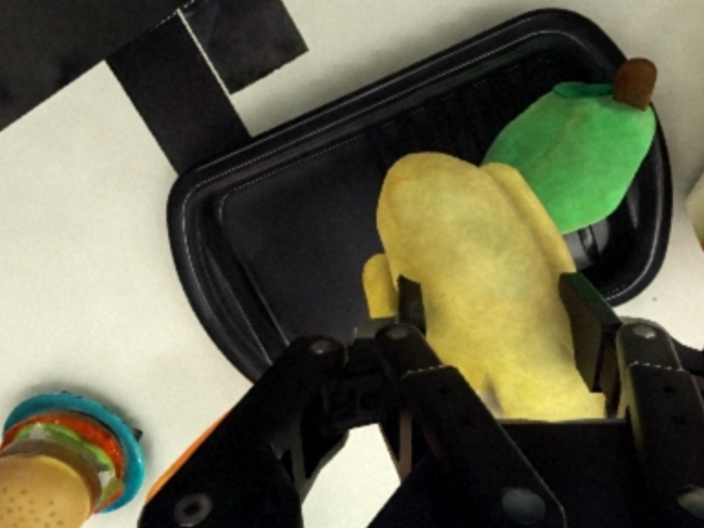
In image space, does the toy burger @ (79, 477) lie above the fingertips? no
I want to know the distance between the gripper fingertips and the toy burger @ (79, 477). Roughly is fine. around 28 cm
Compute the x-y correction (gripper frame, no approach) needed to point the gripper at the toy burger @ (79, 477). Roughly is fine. left: 22 cm, down: 16 cm
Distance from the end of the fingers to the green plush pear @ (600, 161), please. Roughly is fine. around 7 cm
